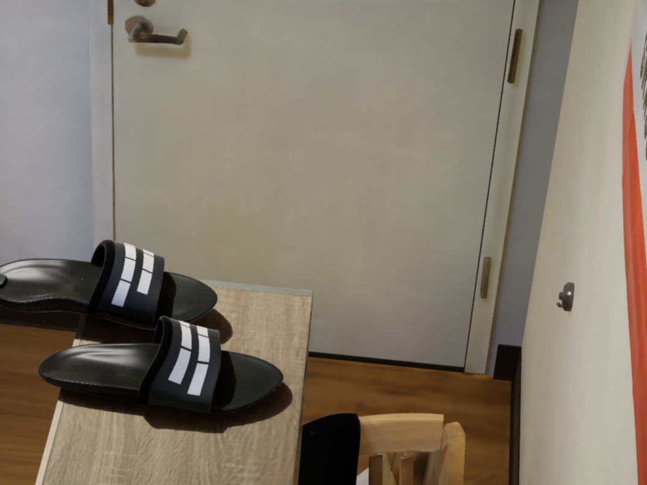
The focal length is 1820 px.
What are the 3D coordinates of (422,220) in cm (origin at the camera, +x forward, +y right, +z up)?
(419.7, 23.0, 5.1)

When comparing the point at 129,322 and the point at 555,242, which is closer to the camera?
the point at 129,322

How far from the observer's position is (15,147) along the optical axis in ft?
13.797

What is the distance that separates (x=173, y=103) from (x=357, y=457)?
1322 mm

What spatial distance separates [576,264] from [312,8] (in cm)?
96.7

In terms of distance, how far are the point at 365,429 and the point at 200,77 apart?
1267 millimetres

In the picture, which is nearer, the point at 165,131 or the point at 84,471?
the point at 84,471

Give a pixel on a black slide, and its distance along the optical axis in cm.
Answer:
[113, 277], 227.3 cm

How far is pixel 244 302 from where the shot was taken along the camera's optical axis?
7.859 feet

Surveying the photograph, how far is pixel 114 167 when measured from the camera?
13.767 ft

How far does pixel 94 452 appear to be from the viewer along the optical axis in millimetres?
2144

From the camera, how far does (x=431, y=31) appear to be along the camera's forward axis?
12.808 ft

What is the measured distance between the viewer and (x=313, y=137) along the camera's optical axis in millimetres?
4094

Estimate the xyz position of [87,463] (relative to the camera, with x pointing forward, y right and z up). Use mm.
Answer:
(2128, -276, -259)

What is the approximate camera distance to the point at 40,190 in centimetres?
427.1

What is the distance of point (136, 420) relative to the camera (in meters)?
2.194

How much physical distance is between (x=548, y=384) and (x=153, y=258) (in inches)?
55.87

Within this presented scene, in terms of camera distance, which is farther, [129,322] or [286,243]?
[286,243]
